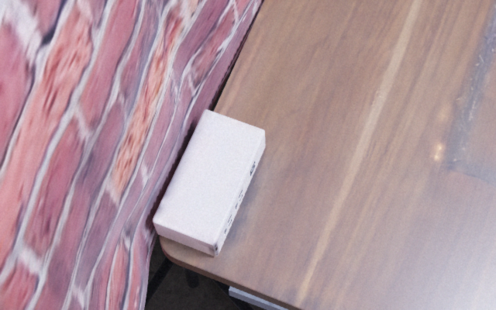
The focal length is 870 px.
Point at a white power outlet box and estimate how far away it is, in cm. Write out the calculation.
Location: (204, 173)
Opposite edges: (182, 244), (236, 120)
Apparent size = sqrt((236 - 182)^2 + (244 - 120)^2) = 135 px
Real size ≈ 14.4 cm
Distance = focal length * real size / apparent size = 870 * 14.4 / 135 = 92.8 cm
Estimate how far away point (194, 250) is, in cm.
93.2
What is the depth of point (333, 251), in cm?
93.1
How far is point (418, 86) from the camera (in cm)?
100.7
